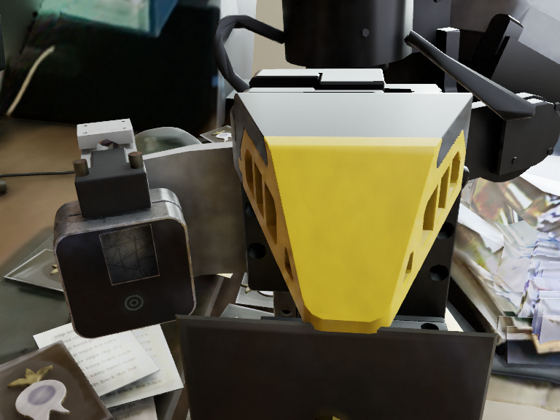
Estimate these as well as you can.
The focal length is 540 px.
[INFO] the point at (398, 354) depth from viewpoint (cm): 9.7
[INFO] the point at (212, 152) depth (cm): 18.8
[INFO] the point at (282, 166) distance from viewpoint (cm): 10.5
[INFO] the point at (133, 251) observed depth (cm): 18.4
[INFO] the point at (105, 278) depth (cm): 17.2
